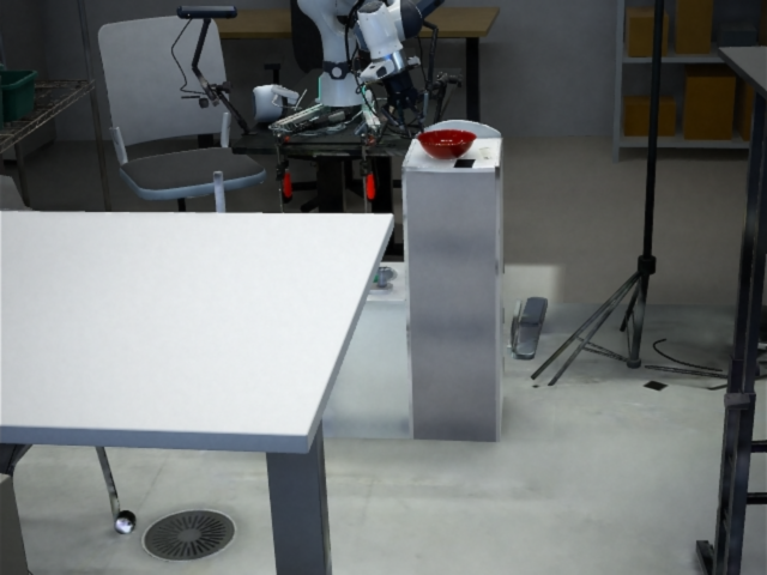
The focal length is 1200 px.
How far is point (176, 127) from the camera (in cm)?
454.7
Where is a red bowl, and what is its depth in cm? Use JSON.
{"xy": [444, 141], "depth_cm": 326.9}
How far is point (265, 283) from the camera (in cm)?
171.2
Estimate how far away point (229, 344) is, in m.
1.52
